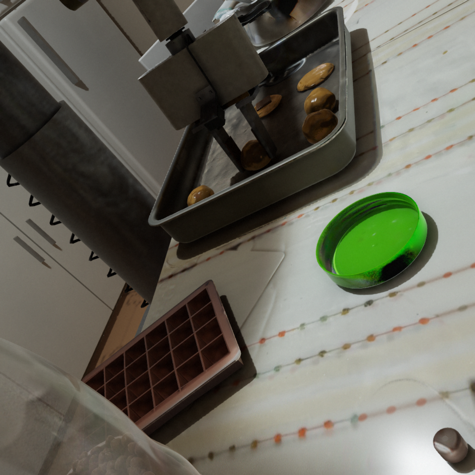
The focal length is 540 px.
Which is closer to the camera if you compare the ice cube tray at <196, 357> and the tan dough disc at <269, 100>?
The ice cube tray is the nearer one.
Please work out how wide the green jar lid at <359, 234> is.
Close to 10.2 cm.
